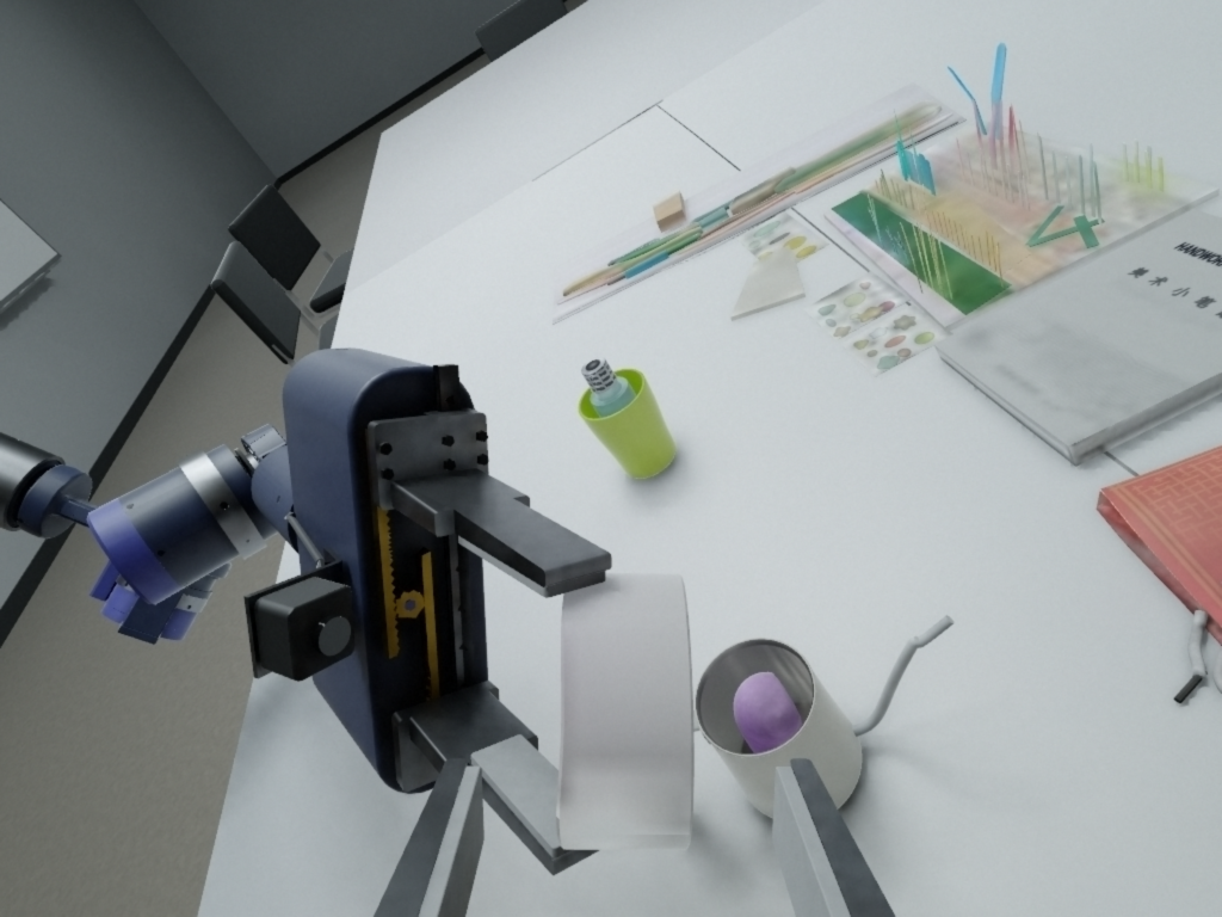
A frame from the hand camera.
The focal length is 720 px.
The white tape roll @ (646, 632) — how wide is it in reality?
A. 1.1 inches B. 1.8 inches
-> A
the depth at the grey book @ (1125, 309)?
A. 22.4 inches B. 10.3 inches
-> A
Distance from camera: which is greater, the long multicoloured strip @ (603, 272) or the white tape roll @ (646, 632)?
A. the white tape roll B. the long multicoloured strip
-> B
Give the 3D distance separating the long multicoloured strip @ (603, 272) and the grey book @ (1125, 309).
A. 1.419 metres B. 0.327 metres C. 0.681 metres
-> C
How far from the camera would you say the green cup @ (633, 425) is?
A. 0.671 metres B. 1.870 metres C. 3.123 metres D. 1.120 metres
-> A
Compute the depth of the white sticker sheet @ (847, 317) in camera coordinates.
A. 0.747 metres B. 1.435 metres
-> A
